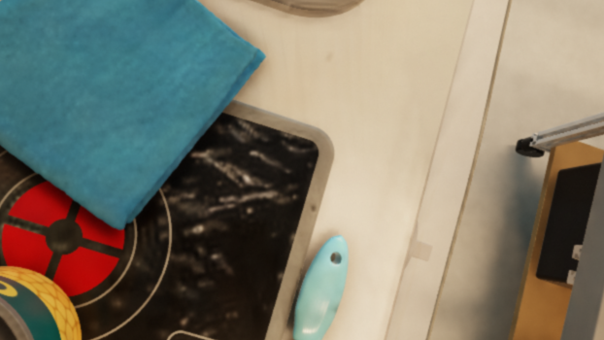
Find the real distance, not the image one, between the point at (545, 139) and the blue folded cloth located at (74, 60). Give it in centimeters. 69.5 cm
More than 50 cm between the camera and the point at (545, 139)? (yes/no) yes
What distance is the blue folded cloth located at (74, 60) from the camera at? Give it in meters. 0.218 m
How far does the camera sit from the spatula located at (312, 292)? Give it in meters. 0.226 m
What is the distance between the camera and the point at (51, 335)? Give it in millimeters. 179 mm
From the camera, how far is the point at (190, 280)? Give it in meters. 0.224 m
